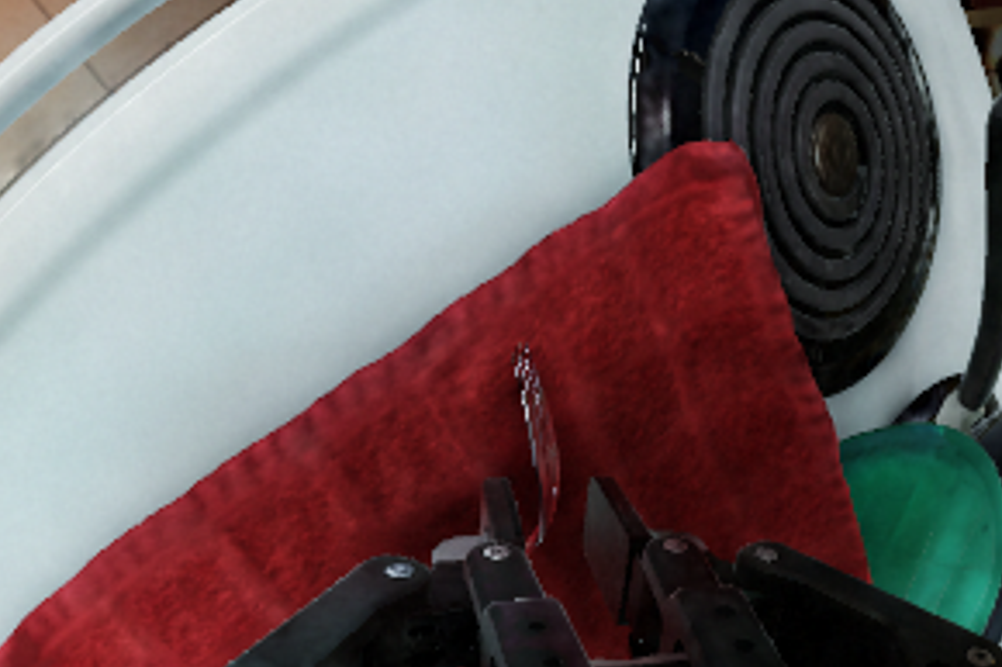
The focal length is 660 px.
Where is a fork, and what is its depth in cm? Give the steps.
Location: (540, 457)
Edges: (534, 363), (544, 534)
Size in pixels = √((544 − 534)² + (534 − 363)²) = 171 px
True size ≈ 4.6 cm
Depth = focal length × true size / size in pixels = 660 × 4.6 / 171 = 17.8 cm
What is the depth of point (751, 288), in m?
0.186
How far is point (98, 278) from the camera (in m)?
0.146
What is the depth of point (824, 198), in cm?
19.4
